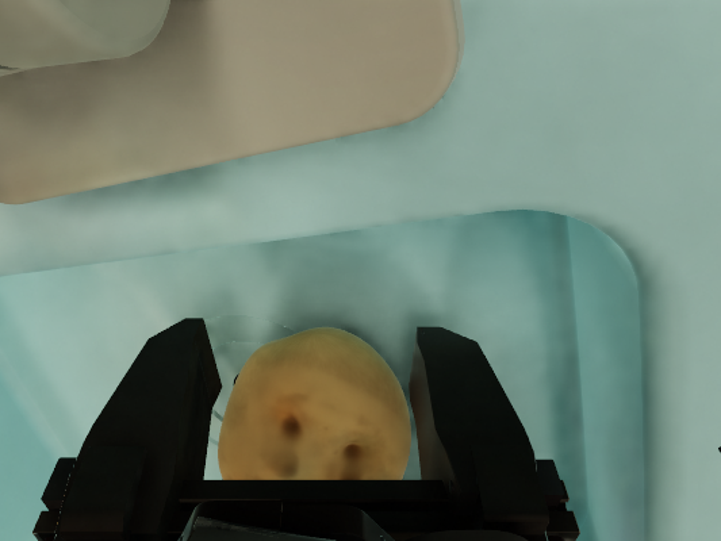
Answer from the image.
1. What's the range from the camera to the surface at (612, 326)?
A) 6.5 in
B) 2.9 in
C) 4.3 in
C
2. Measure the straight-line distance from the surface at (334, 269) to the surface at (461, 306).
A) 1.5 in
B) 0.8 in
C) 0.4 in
A
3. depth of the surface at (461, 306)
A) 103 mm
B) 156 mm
B
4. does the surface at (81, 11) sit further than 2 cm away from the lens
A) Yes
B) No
A
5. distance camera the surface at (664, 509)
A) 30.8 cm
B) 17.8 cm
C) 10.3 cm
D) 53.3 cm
C
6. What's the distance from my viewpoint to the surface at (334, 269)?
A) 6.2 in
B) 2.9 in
A
